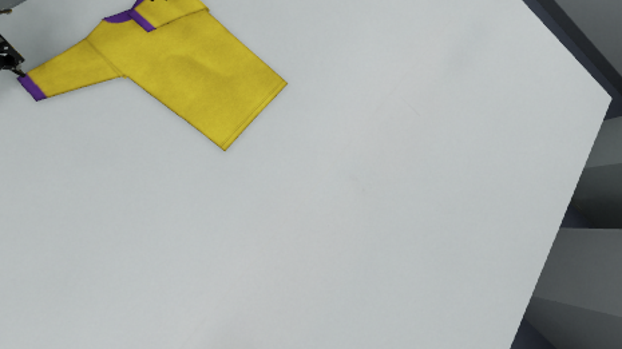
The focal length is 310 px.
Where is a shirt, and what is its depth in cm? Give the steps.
Pixel: (222, 106)
Opposite edges: (94, 28), (224, 150)
Span in pixels = sqrt((224 - 94)**2 + (150 - 28)**2) = 178 px
Physical span ~ 42.0 cm
Depth = focal length * physical span / span in pixels = 310 * 42.0 / 178 = 73.1 cm
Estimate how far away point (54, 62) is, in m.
0.693
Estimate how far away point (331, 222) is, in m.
0.832
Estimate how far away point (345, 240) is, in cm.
83.5
